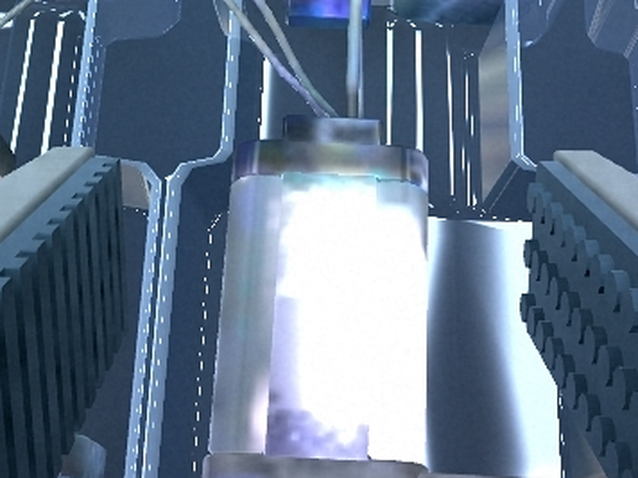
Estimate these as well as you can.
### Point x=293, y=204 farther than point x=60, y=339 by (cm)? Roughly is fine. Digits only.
4

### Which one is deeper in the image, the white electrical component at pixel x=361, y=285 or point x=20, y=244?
white electrical component at pixel x=361, y=285

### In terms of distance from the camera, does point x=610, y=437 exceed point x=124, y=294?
nope

